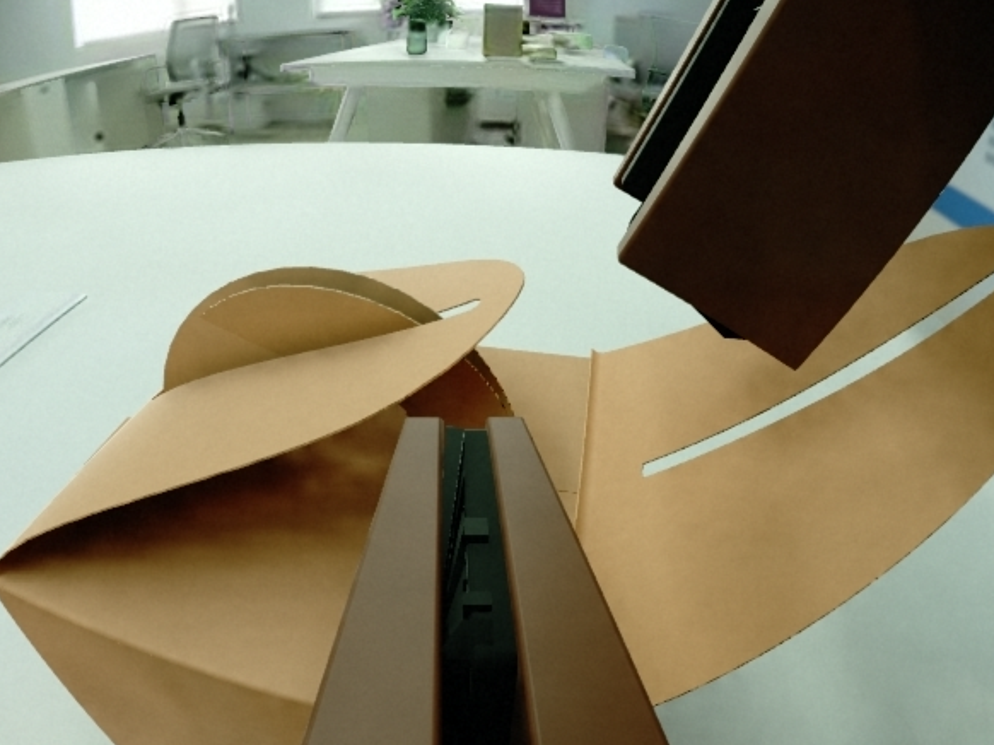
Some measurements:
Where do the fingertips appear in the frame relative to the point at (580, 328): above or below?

Below.

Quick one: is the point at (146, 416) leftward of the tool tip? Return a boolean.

True

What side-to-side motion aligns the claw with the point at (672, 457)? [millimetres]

88 millimetres right.

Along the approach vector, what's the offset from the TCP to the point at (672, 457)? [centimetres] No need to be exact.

15 centimetres.

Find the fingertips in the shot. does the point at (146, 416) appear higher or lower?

Higher.

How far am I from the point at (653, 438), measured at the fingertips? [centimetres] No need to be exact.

5 centimetres.

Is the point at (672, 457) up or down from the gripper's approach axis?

Down.

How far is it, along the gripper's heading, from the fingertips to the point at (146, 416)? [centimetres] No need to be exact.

3 centimetres.

